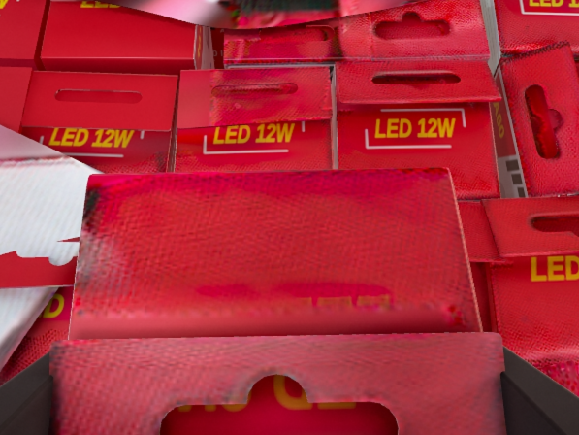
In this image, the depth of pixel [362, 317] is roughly 0.107 m.
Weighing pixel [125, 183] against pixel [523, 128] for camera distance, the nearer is pixel [125, 183].
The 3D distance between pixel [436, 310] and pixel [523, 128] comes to 0.172 m.
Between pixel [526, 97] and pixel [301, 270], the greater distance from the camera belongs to pixel [526, 97].
